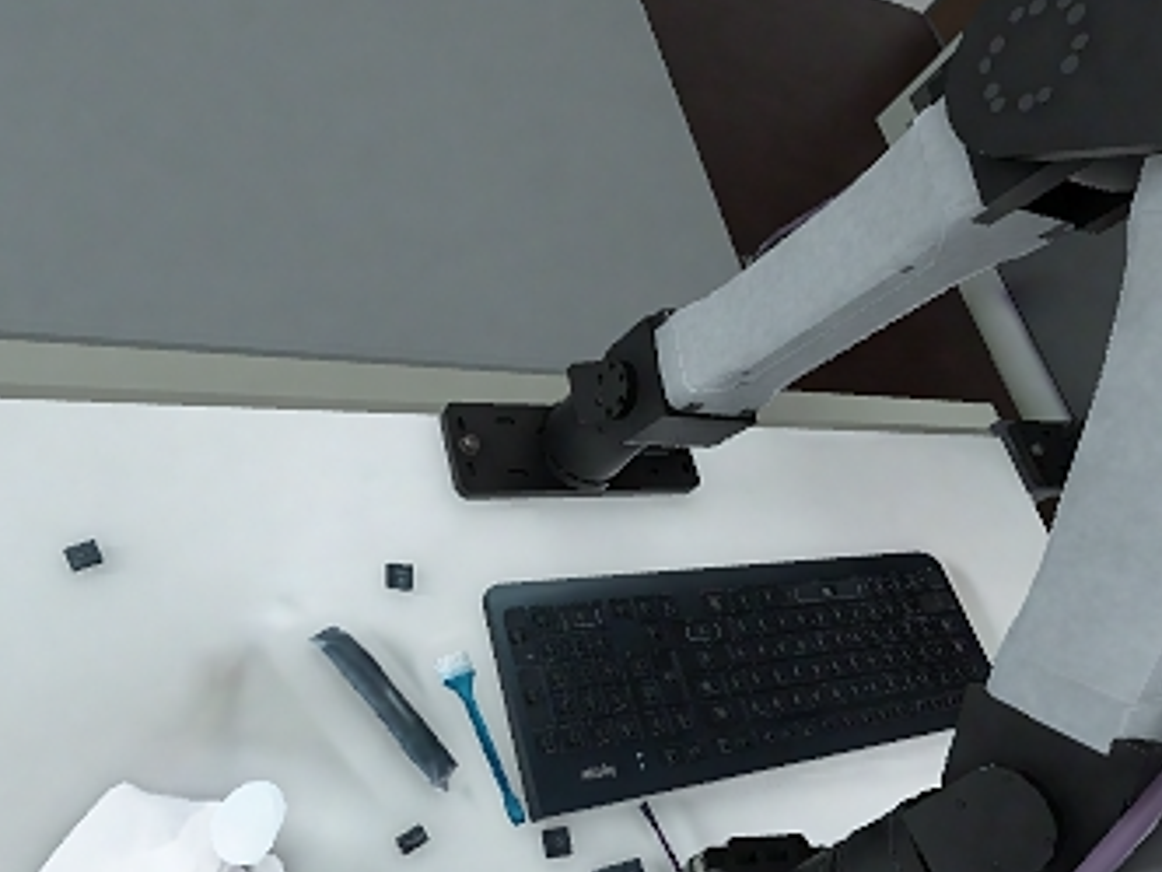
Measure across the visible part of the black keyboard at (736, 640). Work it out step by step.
True size ≈ 14.6 cm
Endpoints: (721, 568), (766, 773)
Apparent size = √((766 - 721)² + (773 - 568)²) = 210 px
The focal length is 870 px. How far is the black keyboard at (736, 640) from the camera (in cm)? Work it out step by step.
Distance = focal length × true size / apparent size = 870 × 14.6 / 210 = 60.5 cm
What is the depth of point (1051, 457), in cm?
86.4
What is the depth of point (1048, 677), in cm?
28.4
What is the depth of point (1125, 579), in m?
0.270
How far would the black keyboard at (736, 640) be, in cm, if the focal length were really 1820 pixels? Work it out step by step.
Distance = focal length × true size / apparent size = 1820 × 14.6 / 210 = 126.5 cm
